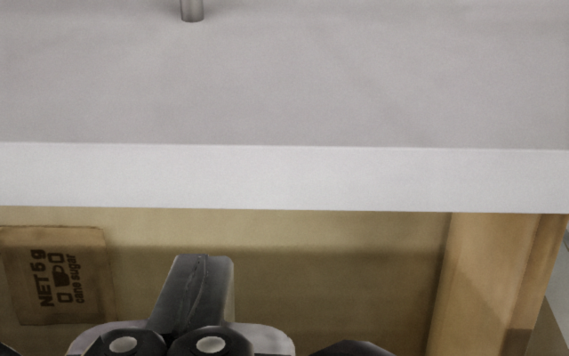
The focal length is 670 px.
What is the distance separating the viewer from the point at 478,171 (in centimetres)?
16.0

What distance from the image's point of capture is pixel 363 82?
184mm

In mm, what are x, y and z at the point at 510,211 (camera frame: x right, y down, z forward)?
(57, 8, 167)

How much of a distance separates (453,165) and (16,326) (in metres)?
0.27

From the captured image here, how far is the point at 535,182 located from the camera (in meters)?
0.16

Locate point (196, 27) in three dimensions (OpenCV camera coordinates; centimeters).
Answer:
(-2.9, -4.9, 21.5)

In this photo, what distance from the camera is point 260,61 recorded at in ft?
0.64

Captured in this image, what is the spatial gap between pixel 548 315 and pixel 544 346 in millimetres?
13

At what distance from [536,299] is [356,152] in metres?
0.10

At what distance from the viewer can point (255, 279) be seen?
322 millimetres

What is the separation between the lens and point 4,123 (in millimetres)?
164

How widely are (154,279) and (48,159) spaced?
0.17 metres

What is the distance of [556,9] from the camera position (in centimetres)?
23.1

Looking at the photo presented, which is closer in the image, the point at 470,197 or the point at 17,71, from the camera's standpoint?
the point at 470,197

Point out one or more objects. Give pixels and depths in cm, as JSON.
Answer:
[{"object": "single sugar packet", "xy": [52, 294], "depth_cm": 32.4}]

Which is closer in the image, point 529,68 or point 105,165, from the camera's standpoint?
point 105,165

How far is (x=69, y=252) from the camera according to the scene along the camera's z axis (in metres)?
0.31

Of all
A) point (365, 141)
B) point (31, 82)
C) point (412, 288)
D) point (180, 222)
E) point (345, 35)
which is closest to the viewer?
point (365, 141)
